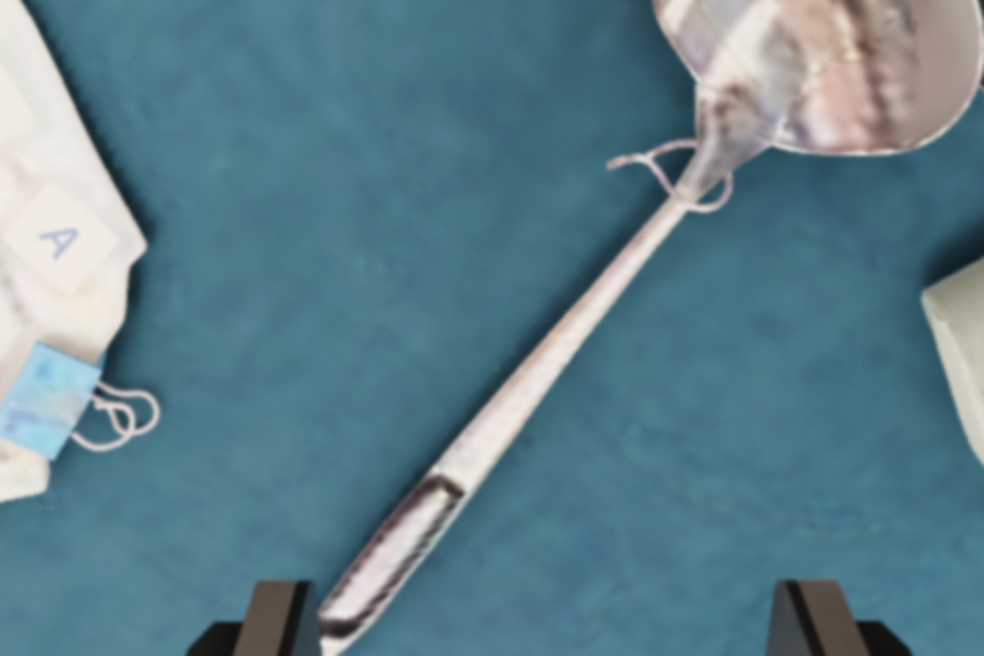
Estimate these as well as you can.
[request] Depth to the blue binder clip at (42, 394), please.
[A] 31 cm
[B] 15 cm
[reply] A
[request] Say how far the tool tip is from the silver metal ladle at (788, 52).
[A] 37 cm
[B] 19 cm
[reply] B
[request] Robot: what's my move to the point at (718, 68) in my own frame, on all axes?
[A] right: 5 cm, up: 4 cm and forward: 16 cm
[B] right: 5 cm, down: 4 cm and forward: 16 cm
[C] left: 5 cm, up: 4 cm and forward: 16 cm
[D] left: 5 cm, down: 4 cm and forward: 16 cm
[reply] A
[request] Which side would I find the blue binder clip at (42, 394) on relative to my fingers, left or right?
[A] right
[B] left
[reply] B
